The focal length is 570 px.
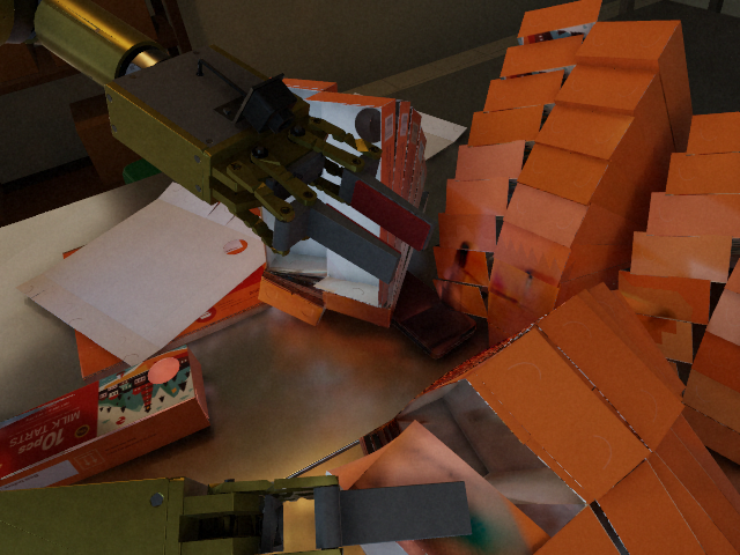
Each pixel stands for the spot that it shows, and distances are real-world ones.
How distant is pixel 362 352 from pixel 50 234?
694mm

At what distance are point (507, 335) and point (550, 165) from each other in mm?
213

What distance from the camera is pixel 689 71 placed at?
1262 mm

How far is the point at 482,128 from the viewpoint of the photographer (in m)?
0.684

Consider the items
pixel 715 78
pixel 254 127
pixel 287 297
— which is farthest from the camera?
pixel 715 78

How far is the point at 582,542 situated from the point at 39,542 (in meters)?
0.236

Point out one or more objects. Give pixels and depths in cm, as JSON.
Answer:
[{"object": "flat carton", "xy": [248, 296], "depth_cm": 84.8}, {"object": "box blank", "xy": [163, 245], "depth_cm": 96.7}, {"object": "dark slab", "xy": [426, 324], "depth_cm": 76.4}]

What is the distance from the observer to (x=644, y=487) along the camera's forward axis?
0.298m

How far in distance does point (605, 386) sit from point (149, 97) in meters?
0.323

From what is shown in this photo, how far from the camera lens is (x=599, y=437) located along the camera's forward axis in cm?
29.8

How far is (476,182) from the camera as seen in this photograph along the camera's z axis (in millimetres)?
682

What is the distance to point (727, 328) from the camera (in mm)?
536

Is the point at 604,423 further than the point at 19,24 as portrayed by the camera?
No

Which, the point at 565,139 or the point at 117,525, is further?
the point at 565,139

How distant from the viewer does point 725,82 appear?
47.36 inches

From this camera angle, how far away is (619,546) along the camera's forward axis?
0.343m

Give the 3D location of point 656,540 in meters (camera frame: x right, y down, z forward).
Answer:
(0.144, 0.132, 0.286)

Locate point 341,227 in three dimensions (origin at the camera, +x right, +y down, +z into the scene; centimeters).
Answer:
(-1.6, -2.9, 32.8)
